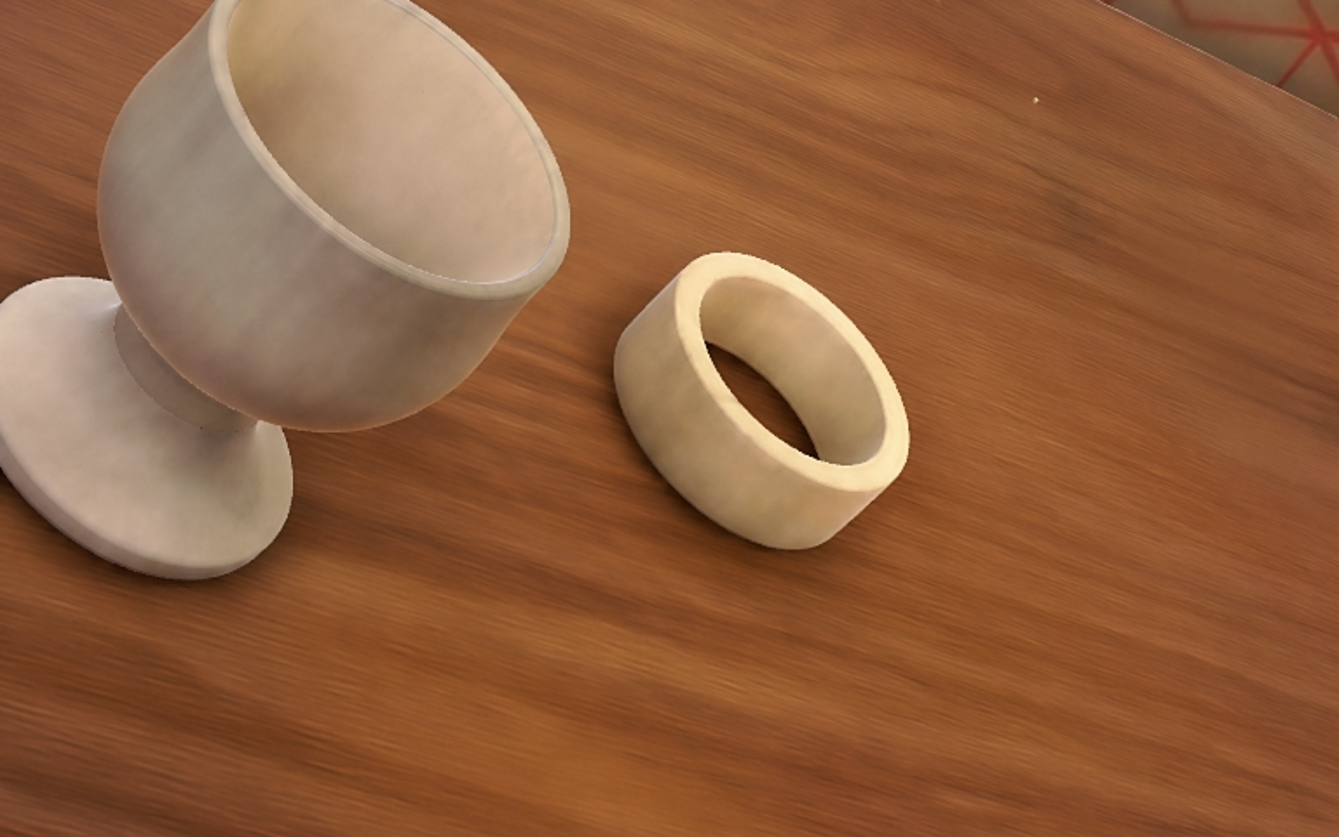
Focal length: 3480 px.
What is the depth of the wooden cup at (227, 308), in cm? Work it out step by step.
Physical size: about 7.1 cm
Opposite edges: (38, 510), (472, 49)
Size in the image = sqrt((472 - 38)^2 + (510 - 49)^2) = 633 px
Depth = focal length * physical size / size in the image = 3480 * 7.1 / 633 = 39.0 cm
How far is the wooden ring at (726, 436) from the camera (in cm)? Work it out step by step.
Physical size: about 4.0 cm
Opposite edges: (655, 298), (864, 507)
Size in the image = sqrt((864 - 655)^2 + (507 - 298)^2) = 296 px
Depth = focal length * physical size / size in the image = 3480 * 4.0 / 296 = 47.0 cm
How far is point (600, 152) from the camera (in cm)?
50.9
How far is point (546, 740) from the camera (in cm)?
42.1
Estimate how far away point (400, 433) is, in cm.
43.9
